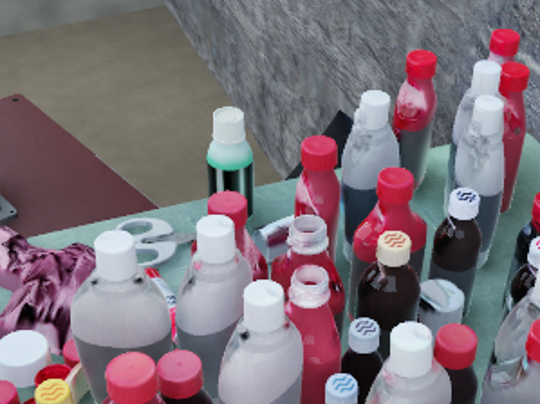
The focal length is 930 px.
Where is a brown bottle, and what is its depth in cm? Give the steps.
Pixel: (450, 242)
Edges: (431, 248), (478, 256)
Size in pixels = √((478 - 431)² + (256 - 248)²) = 48 px
Real size ≈ 4.1 cm
Distance from the camera = focal length · real size / size in pixels = 930 · 4.1 / 48 = 79.4 cm
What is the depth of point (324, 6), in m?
1.755
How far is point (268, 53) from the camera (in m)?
2.138
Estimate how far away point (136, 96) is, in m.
2.508
